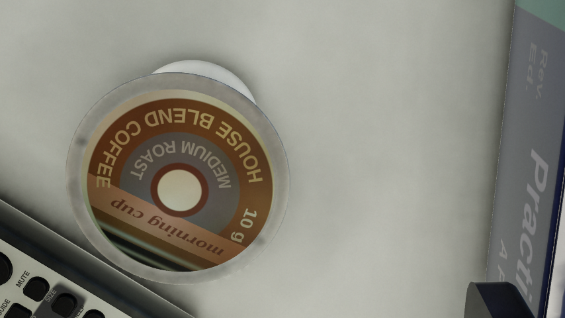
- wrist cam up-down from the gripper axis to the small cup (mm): up by 13
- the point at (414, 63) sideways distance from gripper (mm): right by 50
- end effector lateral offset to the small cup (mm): left by 10
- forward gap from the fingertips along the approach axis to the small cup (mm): 41
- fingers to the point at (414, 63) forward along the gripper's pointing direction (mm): 88
